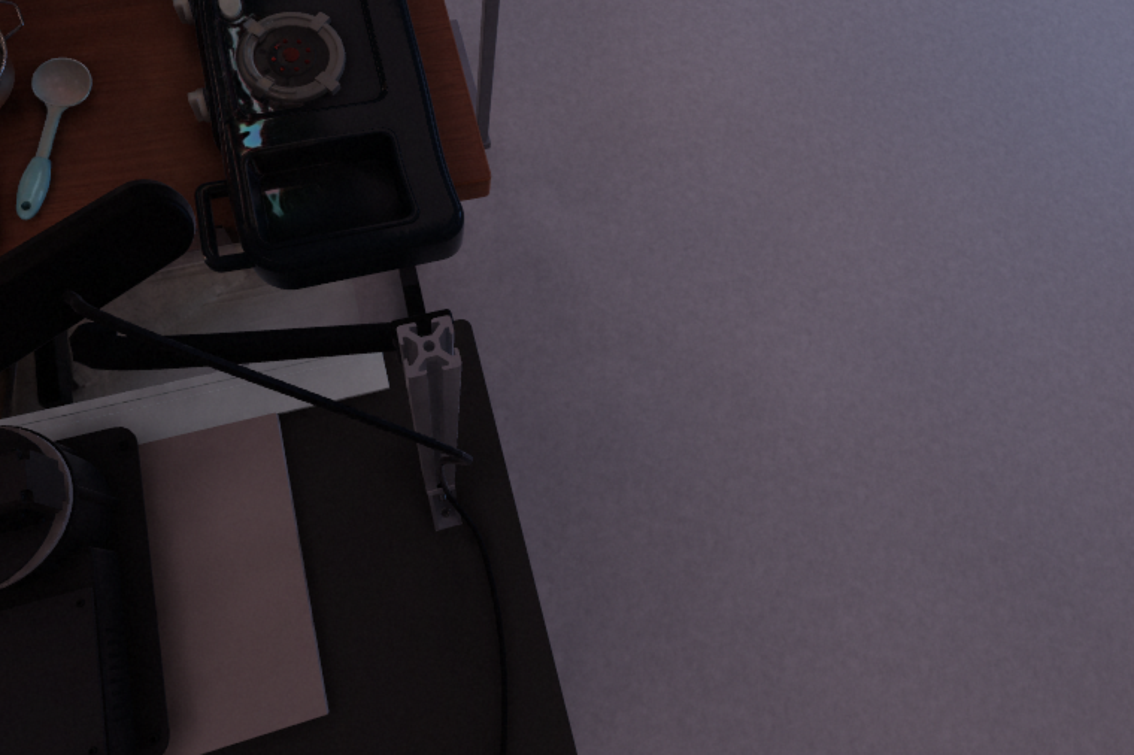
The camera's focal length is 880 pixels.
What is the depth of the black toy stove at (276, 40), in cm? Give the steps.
Real span ≈ 16.3 cm
Endpoints: (200, 52), (411, 19)
Span in the image = √((411 − 200)² + (52 − 19)²) = 214 px
Depth = focal length × real span ÷ span in the image = 880 × 16.3 ÷ 214 = 67.0 cm
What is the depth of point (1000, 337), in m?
1.56
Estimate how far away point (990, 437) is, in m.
1.49
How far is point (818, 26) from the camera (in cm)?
174.7
